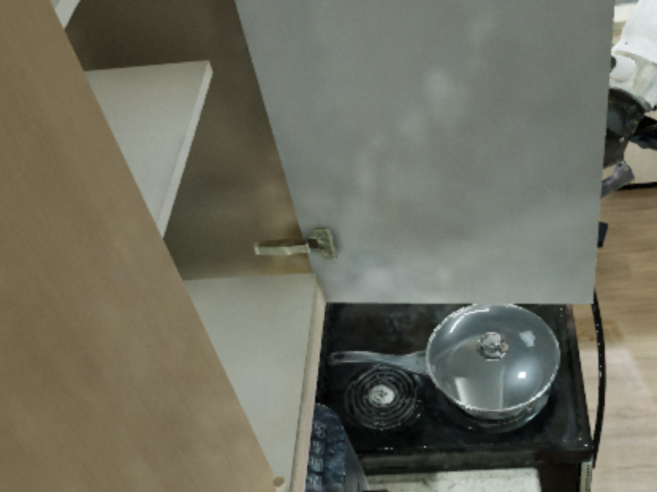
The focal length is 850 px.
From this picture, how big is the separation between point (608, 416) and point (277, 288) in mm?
1779

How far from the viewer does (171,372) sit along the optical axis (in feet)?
2.087

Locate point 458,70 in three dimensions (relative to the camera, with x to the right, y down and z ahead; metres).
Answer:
(0.145, -0.196, 0.940)

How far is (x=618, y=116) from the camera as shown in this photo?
1092 mm

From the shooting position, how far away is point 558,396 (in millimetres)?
1710

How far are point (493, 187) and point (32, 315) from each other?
2.338 ft

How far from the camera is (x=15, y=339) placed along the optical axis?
1.439 feet

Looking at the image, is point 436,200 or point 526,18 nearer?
point 526,18

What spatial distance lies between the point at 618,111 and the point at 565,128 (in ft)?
0.537

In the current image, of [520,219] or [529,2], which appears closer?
[529,2]

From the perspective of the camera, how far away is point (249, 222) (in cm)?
117.6

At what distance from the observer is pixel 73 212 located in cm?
50.5

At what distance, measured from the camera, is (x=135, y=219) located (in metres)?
0.589

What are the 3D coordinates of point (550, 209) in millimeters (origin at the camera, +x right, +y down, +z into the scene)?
(284, -47, 1072)

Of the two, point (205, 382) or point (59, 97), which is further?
point (205, 382)

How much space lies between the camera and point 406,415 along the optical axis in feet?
5.681

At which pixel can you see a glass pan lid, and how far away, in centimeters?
(524,356), 167.5 centimeters

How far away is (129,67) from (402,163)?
34.3cm
